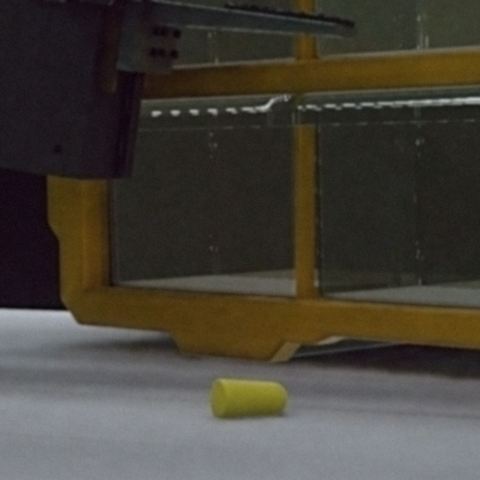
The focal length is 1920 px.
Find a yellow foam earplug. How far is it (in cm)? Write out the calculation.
Pixel: (241, 404)
Endpoints: (210, 398), (287, 398)
Apparent span = 287 − 210 = 77 px
Actual span ≈ 2.5 cm
Distance from the camera = focal length × actual span / apparent span = 1920 × 2.5 / 77 = 62.3 cm
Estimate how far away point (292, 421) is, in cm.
60.4
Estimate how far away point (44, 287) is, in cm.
199.8
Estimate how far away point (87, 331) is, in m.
0.921
